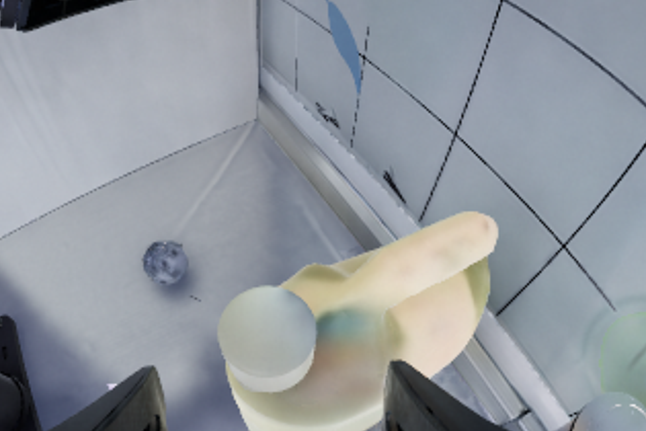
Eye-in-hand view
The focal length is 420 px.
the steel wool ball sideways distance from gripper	left by 107 mm
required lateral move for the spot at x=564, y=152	right
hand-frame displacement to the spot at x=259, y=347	left by 4 mm, down by 24 mm, forward by 46 mm
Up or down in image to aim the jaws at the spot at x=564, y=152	up
